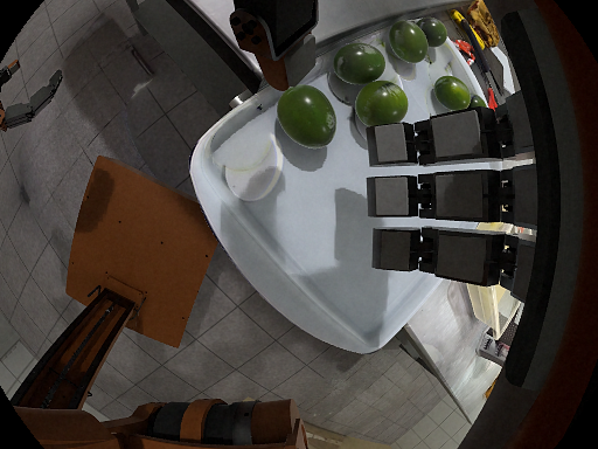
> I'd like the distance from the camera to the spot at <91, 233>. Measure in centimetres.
Close to 64.3 centimetres.
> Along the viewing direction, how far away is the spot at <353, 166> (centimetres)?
The depth is 23.4 centimetres.
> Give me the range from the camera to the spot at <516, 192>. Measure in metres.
Somewhere near 0.081 metres.
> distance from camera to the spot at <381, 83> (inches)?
It's 7.3 inches away.
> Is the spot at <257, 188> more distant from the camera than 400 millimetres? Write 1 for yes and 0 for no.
0
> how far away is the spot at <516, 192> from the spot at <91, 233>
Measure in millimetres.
Around 1061 millimetres.
